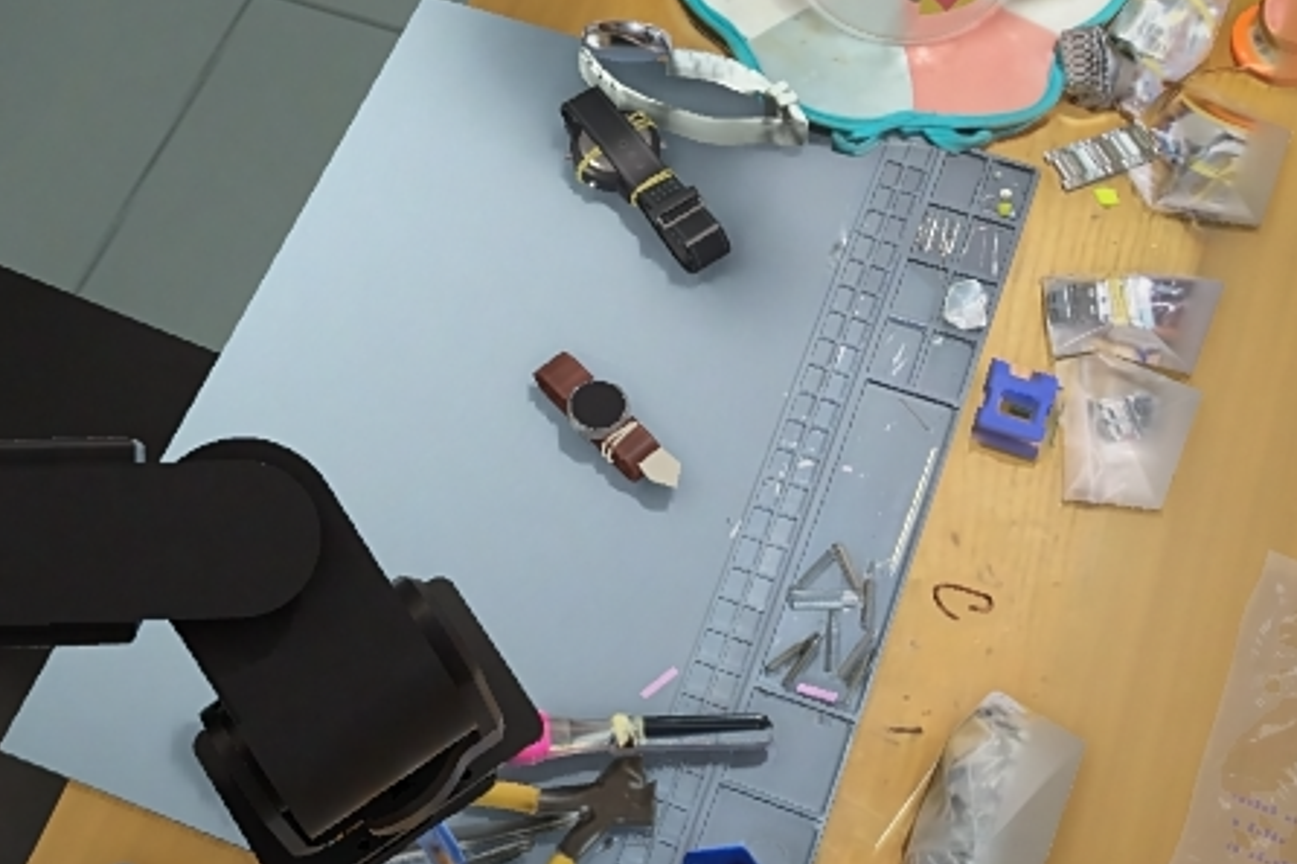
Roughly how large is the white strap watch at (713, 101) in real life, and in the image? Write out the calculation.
True size ≈ 12.1 cm
Edges: (581, 43), (805, 142)
Size in pixels = √((805 − 581)² + (142 − 43)²) = 245 px
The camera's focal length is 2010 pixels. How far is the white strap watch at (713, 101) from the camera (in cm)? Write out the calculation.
Depth = focal length × true size ÷ size in pixels = 2010 × 12.1 ÷ 245 = 99.3 cm
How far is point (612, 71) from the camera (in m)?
1.02
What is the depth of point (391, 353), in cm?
93.2
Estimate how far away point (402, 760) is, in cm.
57.5
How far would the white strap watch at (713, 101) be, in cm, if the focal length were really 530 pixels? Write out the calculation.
Depth = focal length × true size ÷ size in pixels = 530 × 12.1 ÷ 245 = 26.2 cm
